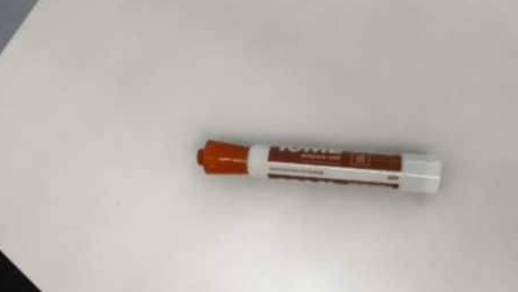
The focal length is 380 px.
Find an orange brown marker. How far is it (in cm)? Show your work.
Position in the image: (281, 166)
Endpoints: (246, 162), (440, 174)
Size in the image = sqrt((440 - 246)^2 + (174 - 162)^2) = 194 px
Physical size ≈ 9.2 cm
Distance from the camera = focal length * physical size / size in the image = 380 * 9.2 / 194 = 18.0 cm
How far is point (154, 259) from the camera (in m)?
0.214
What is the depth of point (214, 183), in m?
0.212
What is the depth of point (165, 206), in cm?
21.6
